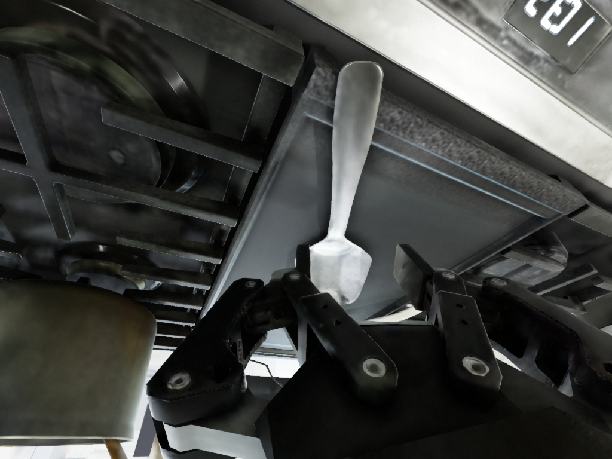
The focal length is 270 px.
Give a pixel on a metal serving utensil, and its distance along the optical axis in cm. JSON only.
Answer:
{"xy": [362, 92], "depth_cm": 13.4}

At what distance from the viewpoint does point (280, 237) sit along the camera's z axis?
24.0 cm

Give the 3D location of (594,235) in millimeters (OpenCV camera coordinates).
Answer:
(366, 8, 347)

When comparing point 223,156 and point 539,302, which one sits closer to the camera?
point 539,302

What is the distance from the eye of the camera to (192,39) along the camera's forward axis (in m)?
0.116

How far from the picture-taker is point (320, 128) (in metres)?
0.161

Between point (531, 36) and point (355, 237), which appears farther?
point (355, 237)

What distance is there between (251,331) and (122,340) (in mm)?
232

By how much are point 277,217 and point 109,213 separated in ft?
0.653

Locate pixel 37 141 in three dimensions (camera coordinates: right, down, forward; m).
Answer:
(-0.150, -0.049, 0.152)

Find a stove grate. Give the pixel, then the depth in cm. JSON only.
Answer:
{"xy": [603, 289], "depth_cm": 36.6}

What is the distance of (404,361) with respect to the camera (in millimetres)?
79

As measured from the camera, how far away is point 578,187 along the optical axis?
229 millimetres

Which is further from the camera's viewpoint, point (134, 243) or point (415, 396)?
point (134, 243)

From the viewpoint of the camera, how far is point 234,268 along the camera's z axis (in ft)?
0.915

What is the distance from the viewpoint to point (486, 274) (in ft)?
1.146

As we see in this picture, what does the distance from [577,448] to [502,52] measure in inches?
7.23

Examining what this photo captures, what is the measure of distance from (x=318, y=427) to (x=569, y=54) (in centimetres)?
22.3

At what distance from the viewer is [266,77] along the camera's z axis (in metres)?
0.149
